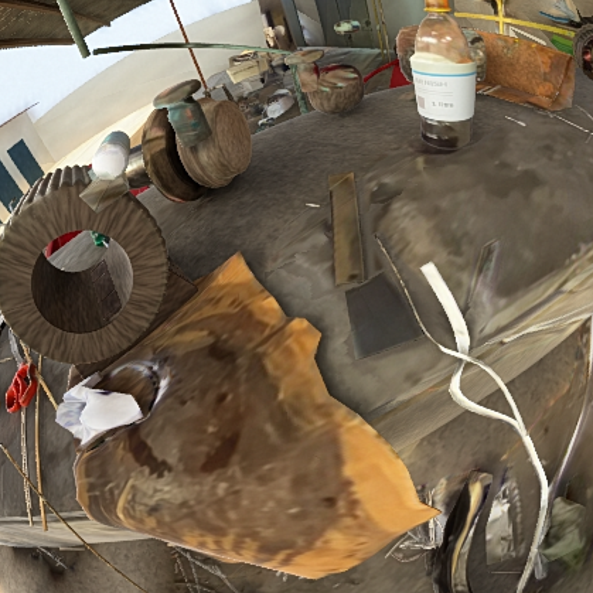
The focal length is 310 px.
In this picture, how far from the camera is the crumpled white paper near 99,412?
24.3 centimeters.
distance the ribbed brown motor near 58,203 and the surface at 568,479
71.8 centimeters.
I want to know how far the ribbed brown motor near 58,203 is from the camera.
19.6 centimeters.
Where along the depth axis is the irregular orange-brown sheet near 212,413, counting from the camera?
24.0 centimeters.
